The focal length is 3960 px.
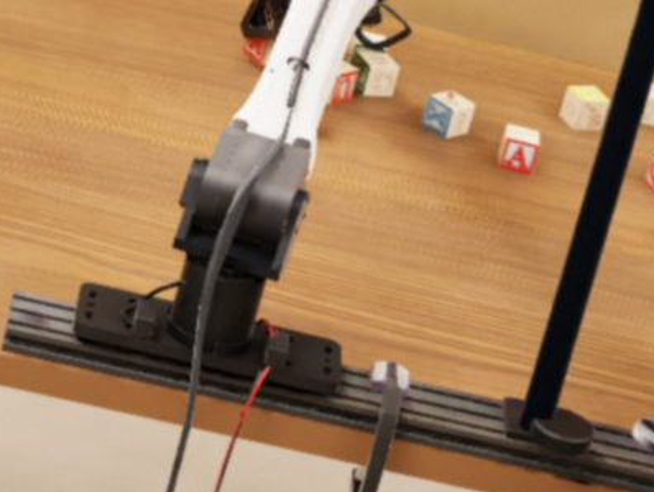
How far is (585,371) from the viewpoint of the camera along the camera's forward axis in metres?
3.098

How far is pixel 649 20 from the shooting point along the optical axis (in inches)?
109.54

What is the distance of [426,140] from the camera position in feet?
11.205

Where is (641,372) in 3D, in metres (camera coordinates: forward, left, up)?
(3.120, -0.248, -0.100)

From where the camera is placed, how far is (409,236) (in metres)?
3.237

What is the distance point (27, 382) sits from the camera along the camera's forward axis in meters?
2.898

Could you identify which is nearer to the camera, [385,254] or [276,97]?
[276,97]

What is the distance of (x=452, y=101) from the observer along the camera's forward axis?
3430mm

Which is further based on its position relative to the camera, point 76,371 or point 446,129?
point 446,129

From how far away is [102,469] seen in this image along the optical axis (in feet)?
14.047

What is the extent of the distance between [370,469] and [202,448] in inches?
58.41

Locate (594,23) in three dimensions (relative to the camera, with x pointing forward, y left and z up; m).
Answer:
(3.644, -0.246, 0.205)

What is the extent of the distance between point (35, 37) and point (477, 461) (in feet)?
2.268

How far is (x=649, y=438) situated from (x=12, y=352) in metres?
0.481

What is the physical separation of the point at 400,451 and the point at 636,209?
0.551 m

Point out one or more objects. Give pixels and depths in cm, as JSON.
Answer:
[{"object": "cube", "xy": [515, 155], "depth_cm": 339.5}]

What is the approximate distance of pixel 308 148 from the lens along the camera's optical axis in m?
2.884

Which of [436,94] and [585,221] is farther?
[436,94]
